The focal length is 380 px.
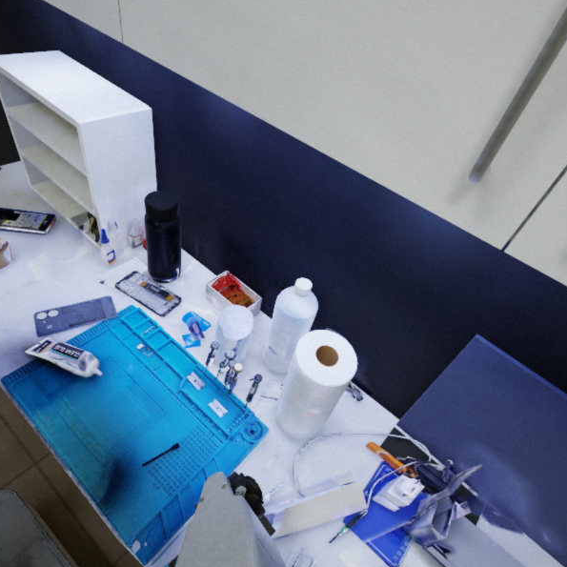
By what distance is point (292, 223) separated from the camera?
2.524ft

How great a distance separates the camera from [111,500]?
63.5cm

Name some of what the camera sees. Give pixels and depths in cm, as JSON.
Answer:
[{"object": "open phone", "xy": [23, 224], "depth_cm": 102.8}, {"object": "white paper towel roll", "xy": [305, 413], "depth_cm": 68.2}, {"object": "blue silicone repair mat", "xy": [159, 411], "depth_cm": 75.6}]

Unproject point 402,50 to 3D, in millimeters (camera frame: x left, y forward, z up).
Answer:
(-77, 246, 151)

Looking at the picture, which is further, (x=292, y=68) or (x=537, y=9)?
(x=292, y=68)

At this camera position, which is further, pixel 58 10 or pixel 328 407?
pixel 58 10

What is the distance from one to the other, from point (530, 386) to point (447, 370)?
0.419 feet

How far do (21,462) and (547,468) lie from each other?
153.1 cm

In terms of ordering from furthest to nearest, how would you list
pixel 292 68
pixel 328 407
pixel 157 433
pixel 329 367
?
pixel 157 433
pixel 328 407
pixel 329 367
pixel 292 68

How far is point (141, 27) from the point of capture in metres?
0.389

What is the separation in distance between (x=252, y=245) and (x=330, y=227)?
0.239 metres

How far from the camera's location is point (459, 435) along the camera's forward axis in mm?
721

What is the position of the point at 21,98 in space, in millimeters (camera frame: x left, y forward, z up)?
(695, 1007, 490)

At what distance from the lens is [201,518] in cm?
39.9

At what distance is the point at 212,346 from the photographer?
75.1 centimetres

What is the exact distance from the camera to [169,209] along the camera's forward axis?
844 mm

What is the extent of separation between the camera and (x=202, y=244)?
102.1cm

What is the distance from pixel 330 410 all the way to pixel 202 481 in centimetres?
26.5
